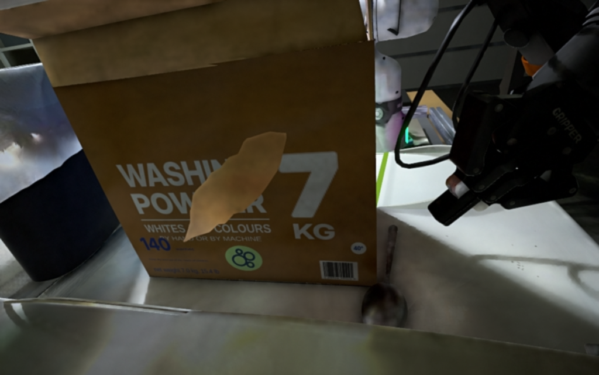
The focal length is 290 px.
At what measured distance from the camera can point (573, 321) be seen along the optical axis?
0.249 metres

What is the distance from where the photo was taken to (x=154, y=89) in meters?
0.246

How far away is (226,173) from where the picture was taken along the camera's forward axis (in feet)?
0.897

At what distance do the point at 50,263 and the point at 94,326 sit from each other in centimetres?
30.6

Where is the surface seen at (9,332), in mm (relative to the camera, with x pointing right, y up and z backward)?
(-174, -87, -172)

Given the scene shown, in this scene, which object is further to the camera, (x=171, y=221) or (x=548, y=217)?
(x=548, y=217)

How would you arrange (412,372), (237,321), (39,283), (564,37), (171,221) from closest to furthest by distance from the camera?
(412,372) → (237,321) → (564,37) → (171,221) → (39,283)

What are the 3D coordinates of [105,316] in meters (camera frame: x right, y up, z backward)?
(-0.112, -0.074, -0.165)

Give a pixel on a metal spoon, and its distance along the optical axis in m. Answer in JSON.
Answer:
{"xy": [379, 303], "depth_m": 0.271}

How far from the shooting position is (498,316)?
0.263m

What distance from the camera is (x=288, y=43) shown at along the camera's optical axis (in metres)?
0.210

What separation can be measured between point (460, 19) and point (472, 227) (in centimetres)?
24.4

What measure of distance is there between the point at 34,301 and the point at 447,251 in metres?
0.372

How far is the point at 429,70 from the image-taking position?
277mm

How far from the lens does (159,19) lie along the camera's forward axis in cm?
22.1

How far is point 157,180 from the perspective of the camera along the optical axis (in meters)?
0.292

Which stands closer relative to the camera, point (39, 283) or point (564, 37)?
point (564, 37)

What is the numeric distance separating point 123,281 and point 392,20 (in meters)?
0.710
